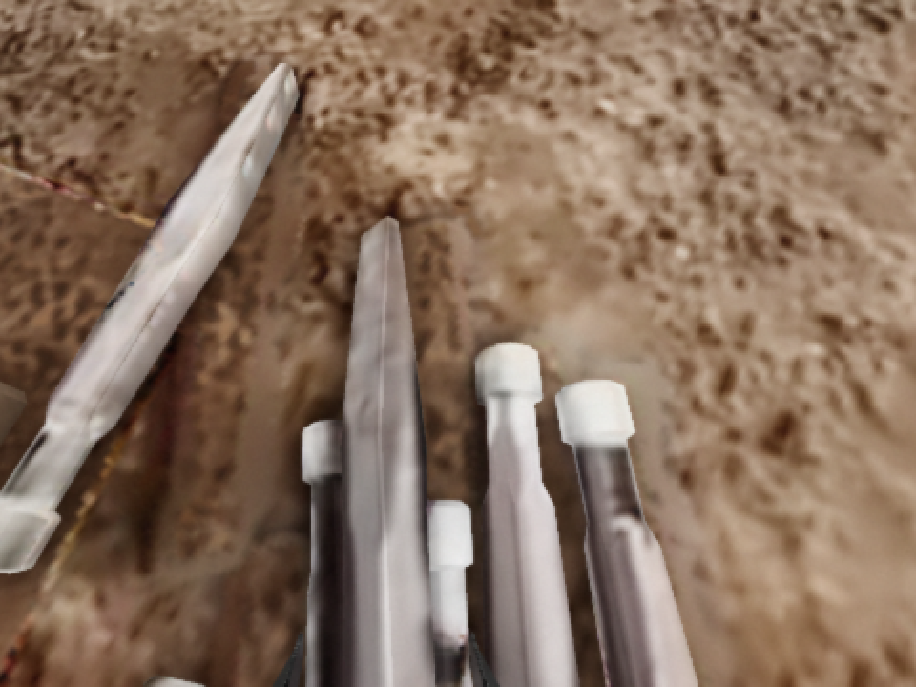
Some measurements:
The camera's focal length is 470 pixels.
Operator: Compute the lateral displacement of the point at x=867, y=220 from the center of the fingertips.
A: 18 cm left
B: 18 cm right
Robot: B
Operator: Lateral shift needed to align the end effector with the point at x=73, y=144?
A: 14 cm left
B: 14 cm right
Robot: A
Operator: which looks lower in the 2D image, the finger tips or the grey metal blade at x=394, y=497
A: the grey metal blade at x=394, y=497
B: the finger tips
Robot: B
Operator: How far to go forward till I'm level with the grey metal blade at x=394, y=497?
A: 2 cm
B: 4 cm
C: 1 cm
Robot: A
